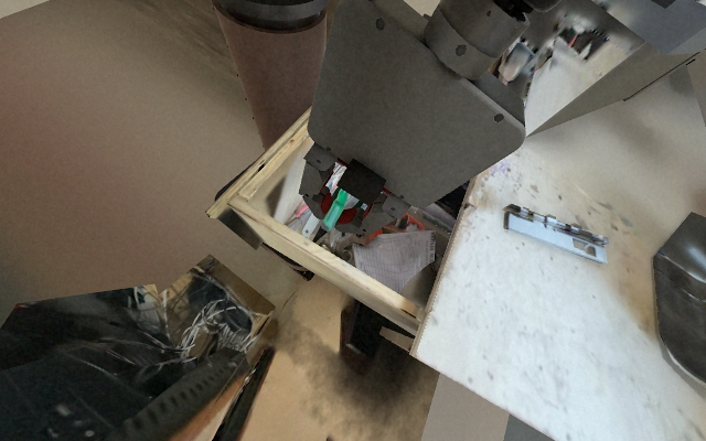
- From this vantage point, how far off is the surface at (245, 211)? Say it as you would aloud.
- Two hundred forty millimetres
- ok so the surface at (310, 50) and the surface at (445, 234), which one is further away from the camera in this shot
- The surface at (445, 234)
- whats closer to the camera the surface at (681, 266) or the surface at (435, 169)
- The surface at (435, 169)
